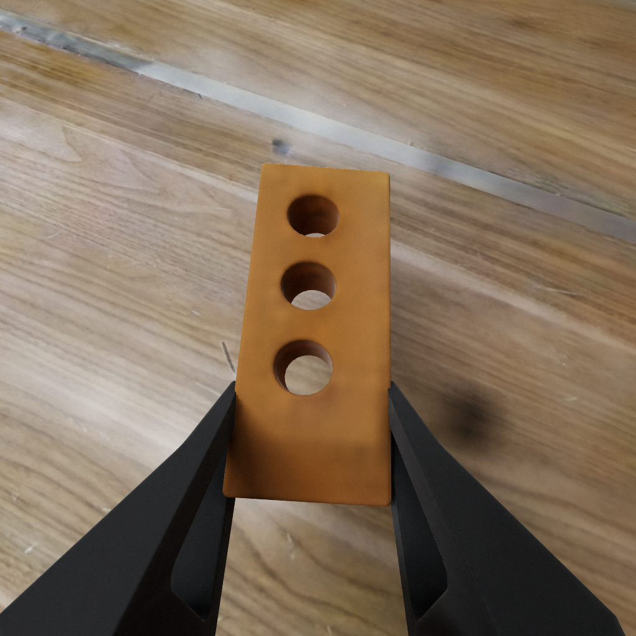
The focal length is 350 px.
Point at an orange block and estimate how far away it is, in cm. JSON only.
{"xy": [323, 458], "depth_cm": 10.7}
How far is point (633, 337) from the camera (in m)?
0.23
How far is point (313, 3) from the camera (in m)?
0.32
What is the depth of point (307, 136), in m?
0.28
